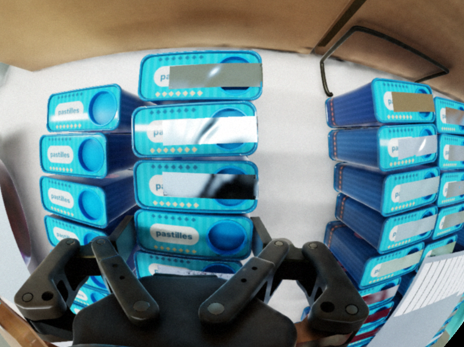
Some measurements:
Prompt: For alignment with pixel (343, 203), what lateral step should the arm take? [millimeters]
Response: About 158 millimeters right.

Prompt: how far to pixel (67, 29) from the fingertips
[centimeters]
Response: I estimate 21.5 centimeters.

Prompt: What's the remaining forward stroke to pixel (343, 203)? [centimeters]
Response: Around 2.8 centimeters forward.

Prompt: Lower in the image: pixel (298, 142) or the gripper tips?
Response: The gripper tips are lower in the image.

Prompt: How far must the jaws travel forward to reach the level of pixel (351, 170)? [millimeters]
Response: 12 millimeters in the pointing direction.

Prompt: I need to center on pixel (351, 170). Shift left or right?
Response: Right, I think.

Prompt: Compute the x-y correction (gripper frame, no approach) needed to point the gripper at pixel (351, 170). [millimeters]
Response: It's 150 millimeters right and 34 millimeters up.

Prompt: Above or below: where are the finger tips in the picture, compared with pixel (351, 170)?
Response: In the picture, the finger tips are below pixel (351, 170).

